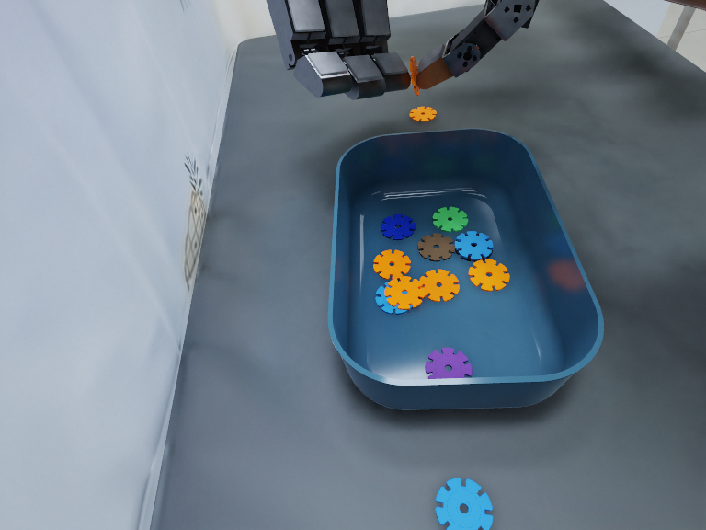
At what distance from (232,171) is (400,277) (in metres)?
0.247

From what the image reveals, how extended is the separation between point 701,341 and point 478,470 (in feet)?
0.607

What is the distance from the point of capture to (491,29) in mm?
311

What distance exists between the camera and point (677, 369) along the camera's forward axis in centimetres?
27.6

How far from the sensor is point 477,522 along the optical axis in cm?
23.0

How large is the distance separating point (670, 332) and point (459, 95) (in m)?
0.361

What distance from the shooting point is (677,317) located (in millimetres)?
299

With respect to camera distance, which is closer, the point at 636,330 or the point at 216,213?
the point at 636,330

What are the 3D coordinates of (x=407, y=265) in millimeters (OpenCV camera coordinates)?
(47, 0, 352)

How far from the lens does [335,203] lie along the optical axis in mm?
318

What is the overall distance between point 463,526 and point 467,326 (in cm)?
13.0

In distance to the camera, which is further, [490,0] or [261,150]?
[261,150]

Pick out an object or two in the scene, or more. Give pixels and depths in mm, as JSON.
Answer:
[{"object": "orange snowflake block", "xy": [432, 278], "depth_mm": 337}, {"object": "blue snowflake block", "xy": [449, 501], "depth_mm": 238}, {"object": "green snowflake block", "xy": [444, 218], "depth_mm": 379}, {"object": "blue storage tray", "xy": [546, 344], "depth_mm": 291}, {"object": "brown snowflake block", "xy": [434, 256], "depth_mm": 352}]

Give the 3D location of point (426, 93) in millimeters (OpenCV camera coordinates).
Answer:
(95, -222, 533)

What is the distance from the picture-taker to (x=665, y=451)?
24.6cm

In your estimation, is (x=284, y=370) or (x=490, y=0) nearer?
(x=284, y=370)

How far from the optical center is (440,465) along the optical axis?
0.830 ft

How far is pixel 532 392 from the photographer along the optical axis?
0.765 ft
